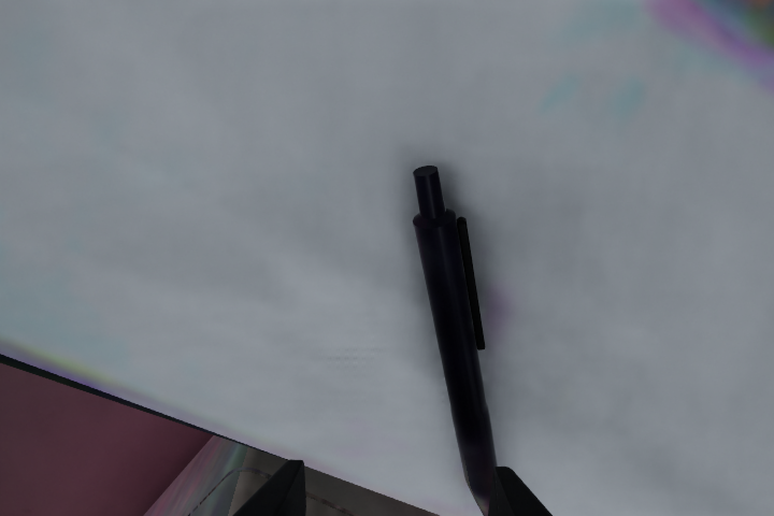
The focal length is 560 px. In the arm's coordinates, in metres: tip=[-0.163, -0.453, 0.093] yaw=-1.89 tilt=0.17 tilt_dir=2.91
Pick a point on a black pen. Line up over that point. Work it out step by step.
Black pen: at (467, 391)
Going straight down, the gripper lands at: (400, 334)
Offset right in the image: about 0.017 m
Offset up in the image: about -0.010 m
Image right, in the arm's axes = (cos(yaw), sin(yaw)) = (cos(-1.89), sin(-1.89)) = (-0.314, -0.949)
Image up, in the arm's axes = (-sin(yaw), cos(yaw)) = (0.949, -0.314)
Move = offset right * image right + offset up * image up = 0.017 * (-0.314, -0.949) + (-0.010) * (0.949, -0.314) = (-0.015, -0.013) m
Target = tip + move = (-0.163, -0.453) + (-0.015, -0.013) = (-0.178, -0.466) m
Length of the move = sqrt((-0.015)^2 + (-0.013)^2) = 0.01985 m
Lined up before moving (within 0.02 m)? 0.01985 < 0.02, so yes
